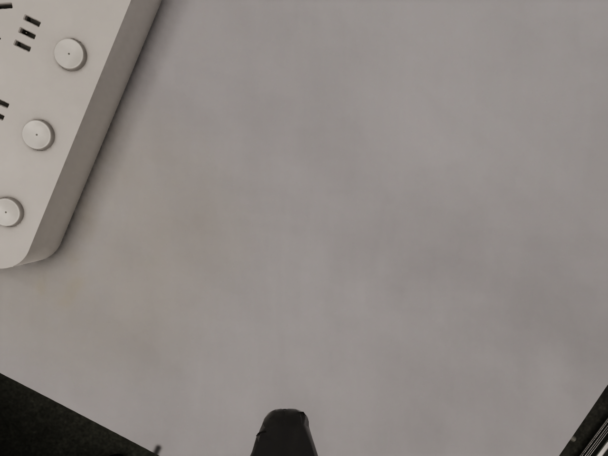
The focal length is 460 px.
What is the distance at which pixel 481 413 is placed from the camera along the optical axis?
282 millimetres

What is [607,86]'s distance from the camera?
10.17 inches

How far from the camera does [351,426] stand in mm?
282

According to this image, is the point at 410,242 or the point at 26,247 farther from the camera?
the point at 410,242

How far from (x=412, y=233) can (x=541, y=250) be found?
0.077 metres

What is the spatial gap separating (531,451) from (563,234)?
136mm

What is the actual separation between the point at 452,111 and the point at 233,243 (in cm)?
14.5

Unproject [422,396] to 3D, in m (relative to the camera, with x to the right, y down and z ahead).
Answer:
(0.072, 0.103, 0.280)

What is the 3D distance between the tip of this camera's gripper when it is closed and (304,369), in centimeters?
18.5

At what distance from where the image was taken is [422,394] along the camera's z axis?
0.280 m

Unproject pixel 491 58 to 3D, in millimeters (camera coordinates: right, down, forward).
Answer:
(104, -94, 255)

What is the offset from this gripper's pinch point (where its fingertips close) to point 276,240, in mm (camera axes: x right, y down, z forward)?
(-12, -35, 170)

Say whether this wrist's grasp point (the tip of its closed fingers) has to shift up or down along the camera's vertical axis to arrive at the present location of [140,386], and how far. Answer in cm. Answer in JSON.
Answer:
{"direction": "down", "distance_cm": 5.3}

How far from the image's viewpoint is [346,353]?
27.6 centimetres

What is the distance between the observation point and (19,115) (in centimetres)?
22.5

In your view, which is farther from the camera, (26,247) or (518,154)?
(518,154)

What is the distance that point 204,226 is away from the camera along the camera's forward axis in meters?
0.265

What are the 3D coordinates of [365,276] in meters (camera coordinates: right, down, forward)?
(0.036, 0.029, 0.270)

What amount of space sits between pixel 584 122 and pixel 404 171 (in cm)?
10.5

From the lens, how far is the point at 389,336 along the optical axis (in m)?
0.275

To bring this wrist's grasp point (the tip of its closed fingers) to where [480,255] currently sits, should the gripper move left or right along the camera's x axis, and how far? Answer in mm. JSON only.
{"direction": "right", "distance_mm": 107}

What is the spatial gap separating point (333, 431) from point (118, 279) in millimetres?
158

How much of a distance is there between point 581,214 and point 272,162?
0.596ft

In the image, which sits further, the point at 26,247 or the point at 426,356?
the point at 426,356

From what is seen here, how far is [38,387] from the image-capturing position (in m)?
0.276
